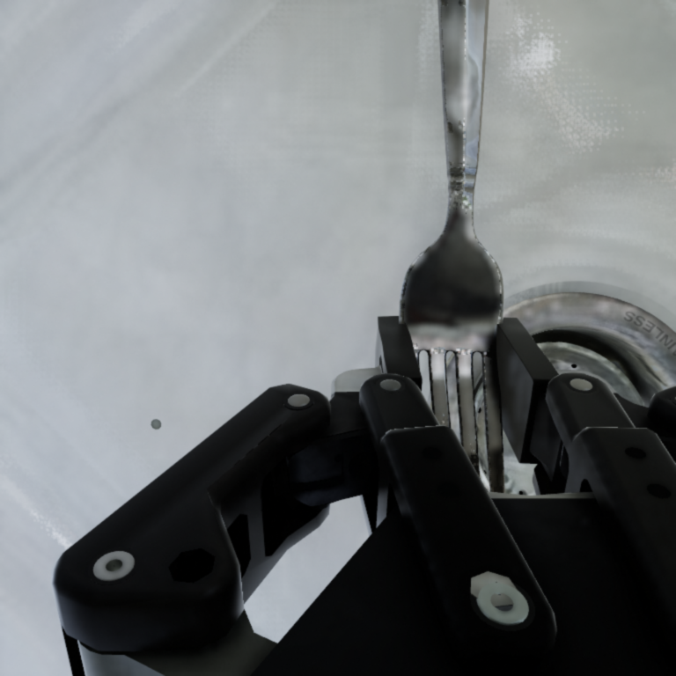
Prompt: Is the point at column 590, row 31 nearer to the camera than the fork at column 462, row 319, or the other way round?
Response: Closer: the fork at column 462, row 319

Prompt: Which of these is closer to the viewer: the point at column 34, row 9 or the point at column 141, row 613?
Response: That would be the point at column 141, row 613.

Prompt: As seen in the photo, which lies farther from the camera: the point at column 183, row 640 or the point at column 198, row 383?
Response: It's the point at column 198, row 383.

